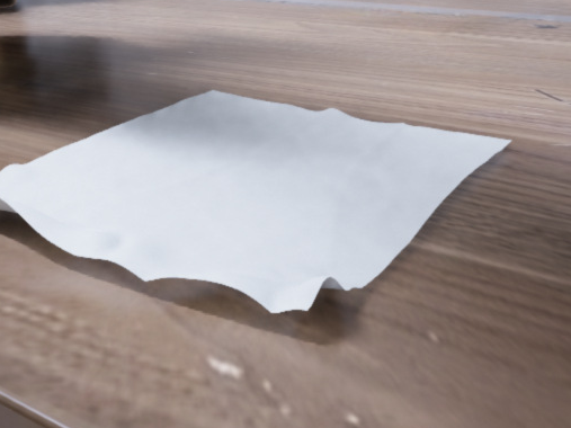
1. Let me know the depth of the white sheet at (286, 237).
Roughly 7.9 inches from the viewpoint.
2. Between the spot at (278, 59) and the spot at (45, 127), which is at greater depth?
The spot at (278, 59), by depth.
3. Distance from camera: which is greater, the spot at (523, 188) or the spot at (137, 256)?
That's the spot at (523, 188).
4. Compute the depth of the spot at (98, 412) in camera coordinates.
Estimated at 5.5 inches.
